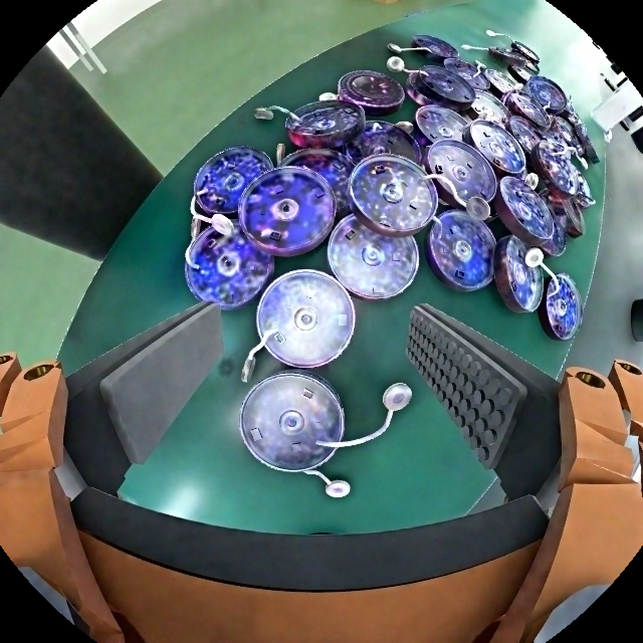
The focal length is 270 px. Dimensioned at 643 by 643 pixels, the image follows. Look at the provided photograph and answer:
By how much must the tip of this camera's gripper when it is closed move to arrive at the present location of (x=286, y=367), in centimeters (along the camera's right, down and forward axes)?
(-2.0, 3.0, 6.4)

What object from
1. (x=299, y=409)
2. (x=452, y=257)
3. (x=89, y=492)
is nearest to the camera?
(x=89, y=492)

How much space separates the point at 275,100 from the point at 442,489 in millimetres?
363

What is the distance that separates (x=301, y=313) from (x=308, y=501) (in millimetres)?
138

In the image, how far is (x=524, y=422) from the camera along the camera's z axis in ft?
0.12

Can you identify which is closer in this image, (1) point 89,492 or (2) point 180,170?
(1) point 89,492

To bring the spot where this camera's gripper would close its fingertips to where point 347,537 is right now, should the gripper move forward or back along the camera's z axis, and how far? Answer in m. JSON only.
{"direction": "back", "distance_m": 0.094}

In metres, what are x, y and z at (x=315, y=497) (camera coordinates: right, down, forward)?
(-0.004, 0.129, 0.169)

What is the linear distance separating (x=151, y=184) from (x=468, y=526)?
1.216 feet

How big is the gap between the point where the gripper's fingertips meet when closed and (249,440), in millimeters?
90

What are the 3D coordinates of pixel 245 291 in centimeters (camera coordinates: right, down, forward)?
(-4.9, -1.9, 17.0)

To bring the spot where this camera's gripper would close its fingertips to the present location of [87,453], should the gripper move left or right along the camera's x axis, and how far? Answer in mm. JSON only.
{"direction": "left", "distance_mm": 37}

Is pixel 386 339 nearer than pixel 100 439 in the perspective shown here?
No

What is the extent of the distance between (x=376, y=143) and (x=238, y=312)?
168 mm

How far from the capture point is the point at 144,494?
6.49 inches

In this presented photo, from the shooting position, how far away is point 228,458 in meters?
0.17

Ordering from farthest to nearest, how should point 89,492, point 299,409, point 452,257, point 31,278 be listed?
point 31,278 > point 452,257 > point 299,409 > point 89,492

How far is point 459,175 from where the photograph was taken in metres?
0.16

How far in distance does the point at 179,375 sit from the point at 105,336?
6.95 inches

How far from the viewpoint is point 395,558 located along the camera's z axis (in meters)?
0.01

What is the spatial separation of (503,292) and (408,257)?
75mm

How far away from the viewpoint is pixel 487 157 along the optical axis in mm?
167

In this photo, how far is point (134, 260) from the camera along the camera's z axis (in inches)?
6.92

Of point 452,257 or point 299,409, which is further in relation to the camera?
point 452,257

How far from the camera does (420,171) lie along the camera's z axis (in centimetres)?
15.9

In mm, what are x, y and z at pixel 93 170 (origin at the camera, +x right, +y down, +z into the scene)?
(-209, -139, 156)

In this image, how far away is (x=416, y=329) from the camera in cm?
9.1
